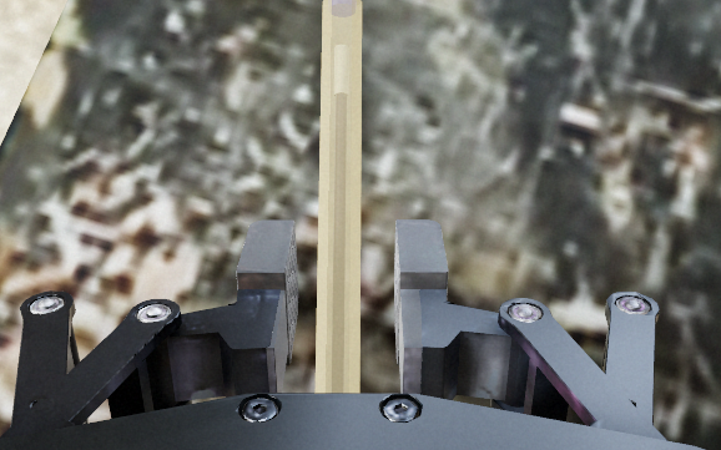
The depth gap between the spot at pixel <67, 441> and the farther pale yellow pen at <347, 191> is 5.7 cm.
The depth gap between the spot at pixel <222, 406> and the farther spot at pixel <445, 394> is 2.5 cm.
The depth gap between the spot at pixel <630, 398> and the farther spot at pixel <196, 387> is 2.2 cm.
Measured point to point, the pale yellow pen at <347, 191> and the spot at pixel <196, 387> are 4.5 cm apart.
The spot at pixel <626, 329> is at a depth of 11.0 cm.
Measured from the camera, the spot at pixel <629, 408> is 9.6 cm away.
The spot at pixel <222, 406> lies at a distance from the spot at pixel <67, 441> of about 1.7 cm.
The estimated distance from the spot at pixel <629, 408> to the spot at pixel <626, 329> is 1.7 cm.
